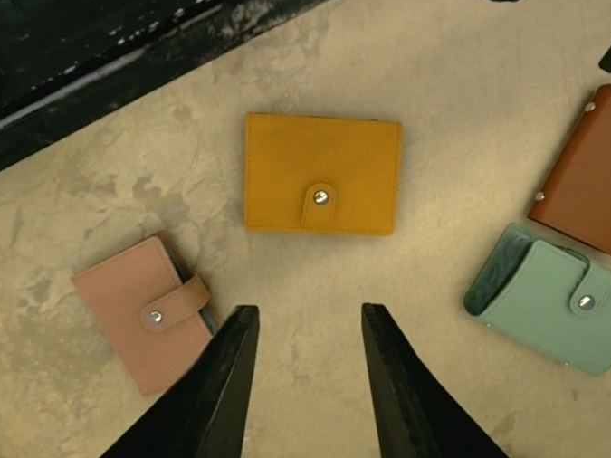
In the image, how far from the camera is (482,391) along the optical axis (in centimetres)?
25.2

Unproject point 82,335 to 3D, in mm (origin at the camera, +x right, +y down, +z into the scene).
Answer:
(-180, 78, 249)

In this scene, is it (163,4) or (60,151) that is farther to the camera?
(60,151)

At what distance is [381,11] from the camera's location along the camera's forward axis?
0.165m

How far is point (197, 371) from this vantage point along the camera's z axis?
0.250 feet

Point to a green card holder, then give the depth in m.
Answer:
[506, 289], 0.192 m

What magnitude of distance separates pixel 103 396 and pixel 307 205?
0.242 metres

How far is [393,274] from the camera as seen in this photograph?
224 millimetres

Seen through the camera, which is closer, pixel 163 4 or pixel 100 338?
pixel 163 4

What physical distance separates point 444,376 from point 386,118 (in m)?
0.217

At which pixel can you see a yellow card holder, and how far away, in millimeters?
(322, 195), 179 millimeters

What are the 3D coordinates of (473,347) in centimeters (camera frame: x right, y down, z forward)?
(14.0, 8.9, 24.0)

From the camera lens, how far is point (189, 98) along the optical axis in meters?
0.189

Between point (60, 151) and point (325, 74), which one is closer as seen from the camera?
point (325, 74)

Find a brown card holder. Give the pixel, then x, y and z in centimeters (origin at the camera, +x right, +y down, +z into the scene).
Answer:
(605, 210), at (21.0, -1.7, 18.2)

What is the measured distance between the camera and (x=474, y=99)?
0.181 metres

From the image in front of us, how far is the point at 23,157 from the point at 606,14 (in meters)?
0.450

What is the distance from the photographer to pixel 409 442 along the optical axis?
6.1cm

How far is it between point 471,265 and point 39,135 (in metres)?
0.355

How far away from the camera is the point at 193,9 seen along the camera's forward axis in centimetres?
16.8
